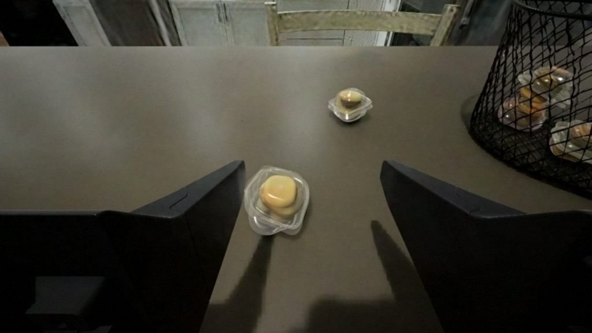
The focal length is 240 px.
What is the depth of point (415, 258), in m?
0.087
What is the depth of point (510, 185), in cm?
19.1
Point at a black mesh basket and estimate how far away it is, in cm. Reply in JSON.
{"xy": [495, 152], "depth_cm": 21.4}
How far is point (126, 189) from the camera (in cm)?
18.5
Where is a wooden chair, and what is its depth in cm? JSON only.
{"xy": [407, 23], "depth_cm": 59.7}
